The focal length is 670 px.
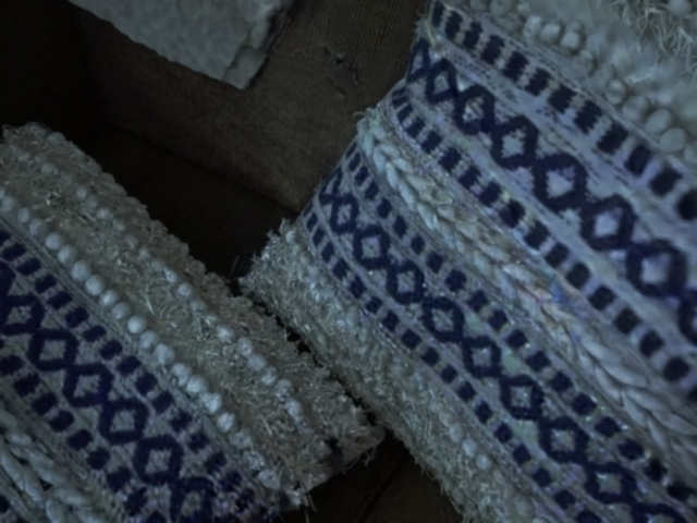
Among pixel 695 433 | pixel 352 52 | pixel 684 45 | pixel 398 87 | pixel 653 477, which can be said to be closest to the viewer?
pixel 684 45

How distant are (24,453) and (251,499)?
6.95 inches

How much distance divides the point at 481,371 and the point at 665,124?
0.228 metres

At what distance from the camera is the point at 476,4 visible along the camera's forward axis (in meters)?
0.466

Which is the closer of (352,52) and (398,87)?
(398,87)

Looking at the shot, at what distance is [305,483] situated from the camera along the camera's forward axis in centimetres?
56.8

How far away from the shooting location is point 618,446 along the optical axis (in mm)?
476

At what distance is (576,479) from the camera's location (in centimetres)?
50.2

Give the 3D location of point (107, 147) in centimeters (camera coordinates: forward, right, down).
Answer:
(87.4, -31.3, -14.8)

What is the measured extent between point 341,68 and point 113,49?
1.034ft

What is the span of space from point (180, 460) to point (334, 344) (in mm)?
164

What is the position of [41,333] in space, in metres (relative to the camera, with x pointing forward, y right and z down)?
(0.560, -0.255, 0.060)

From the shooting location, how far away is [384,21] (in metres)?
0.606

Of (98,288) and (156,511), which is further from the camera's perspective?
(98,288)

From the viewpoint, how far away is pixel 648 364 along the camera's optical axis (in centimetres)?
44.4

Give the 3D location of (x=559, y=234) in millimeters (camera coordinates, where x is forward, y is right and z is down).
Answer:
(460, 144, -18)

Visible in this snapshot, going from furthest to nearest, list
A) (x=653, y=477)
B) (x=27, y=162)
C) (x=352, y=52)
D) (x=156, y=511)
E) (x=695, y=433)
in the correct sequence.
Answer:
(x=27, y=162) > (x=352, y=52) > (x=156, y=511) > (x=653, y=477) > (x=695, y=433)

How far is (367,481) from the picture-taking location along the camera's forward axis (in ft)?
2.046

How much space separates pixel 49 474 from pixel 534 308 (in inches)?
14.69

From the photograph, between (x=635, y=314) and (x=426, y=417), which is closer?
(x=635, y=314)

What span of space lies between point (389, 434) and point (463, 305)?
192mm

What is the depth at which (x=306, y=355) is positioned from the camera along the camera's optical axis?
630 millimetres

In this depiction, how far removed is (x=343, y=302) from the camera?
22.76 inches
